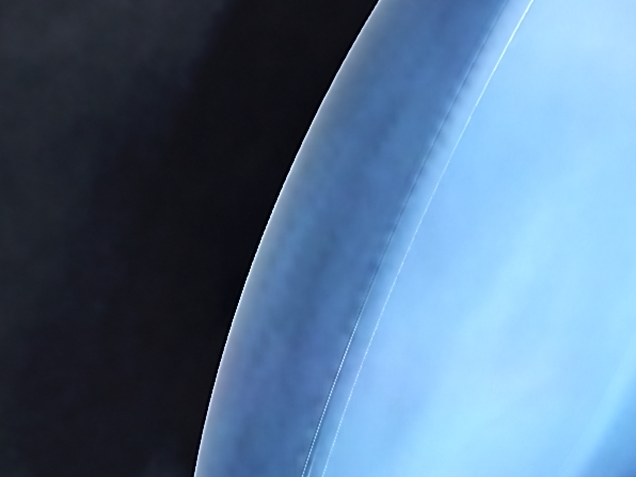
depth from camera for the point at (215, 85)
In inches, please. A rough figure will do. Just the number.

4

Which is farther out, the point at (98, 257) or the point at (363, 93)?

point at (98, 257)

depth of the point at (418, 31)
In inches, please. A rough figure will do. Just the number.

3

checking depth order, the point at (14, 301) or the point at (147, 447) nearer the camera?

point at (14, 301)

